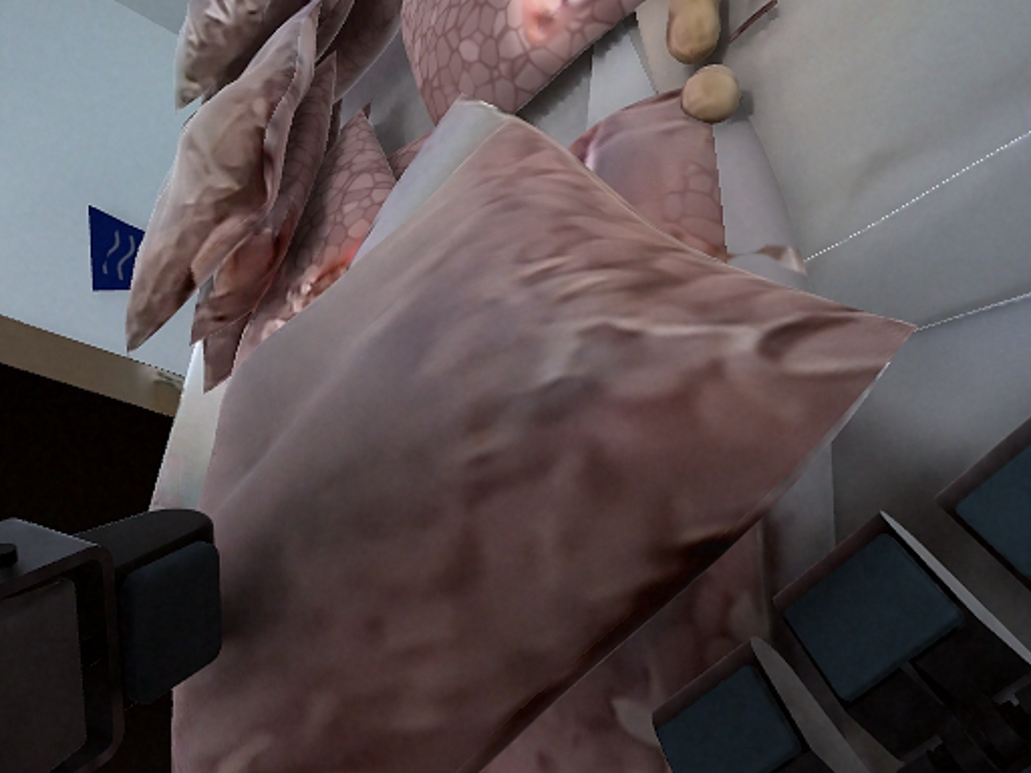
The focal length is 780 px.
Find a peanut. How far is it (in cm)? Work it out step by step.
Position in the image: (697, 95)
Endpoints: (698, 120), (725, 66)
Size in pixels = √((725 − 698)² + (120 − 66)²) = 60 px
Actual size ≈ 1.8 cm
Depth = focal length × actual size / size in pixels = 780 × 1.8 / 60 = 23.4 cm
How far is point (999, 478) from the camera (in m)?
0.12
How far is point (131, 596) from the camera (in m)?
0.12
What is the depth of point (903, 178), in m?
0.19
